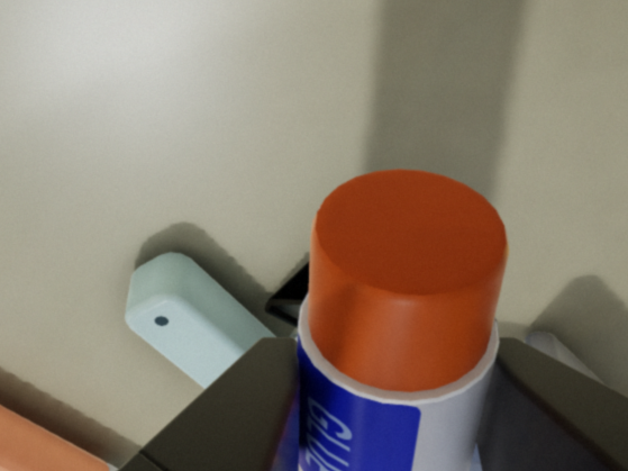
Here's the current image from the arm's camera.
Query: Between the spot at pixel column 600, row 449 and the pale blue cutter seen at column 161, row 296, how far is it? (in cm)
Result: 9.6 cm.
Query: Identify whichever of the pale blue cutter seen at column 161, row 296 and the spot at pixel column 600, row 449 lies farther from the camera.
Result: The pale blue cutter seen at column 161, row 296.
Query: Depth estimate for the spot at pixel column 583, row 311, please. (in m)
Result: 0.181 m.
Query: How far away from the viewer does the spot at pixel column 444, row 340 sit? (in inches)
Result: 3.4 in.
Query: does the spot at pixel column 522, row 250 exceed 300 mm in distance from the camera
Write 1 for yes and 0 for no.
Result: 0
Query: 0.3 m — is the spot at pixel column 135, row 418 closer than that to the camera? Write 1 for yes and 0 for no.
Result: 1
